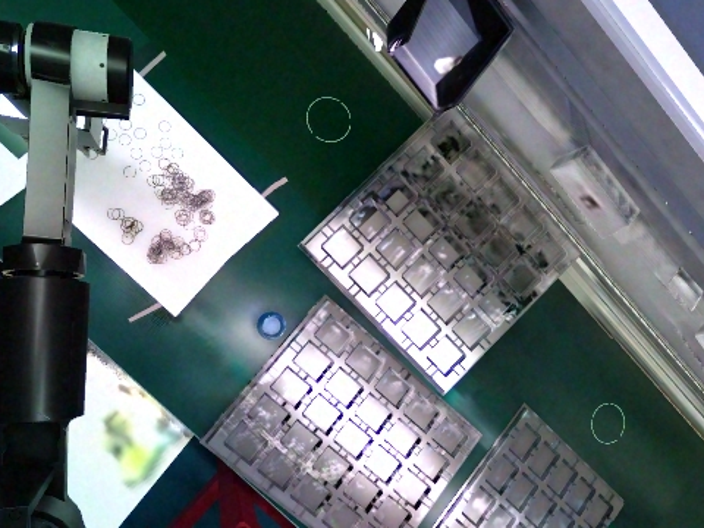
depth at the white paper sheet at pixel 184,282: 86.3 centimeters
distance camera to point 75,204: 82.7 centimeters
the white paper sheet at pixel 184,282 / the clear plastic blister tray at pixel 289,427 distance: 27.5 centimeters
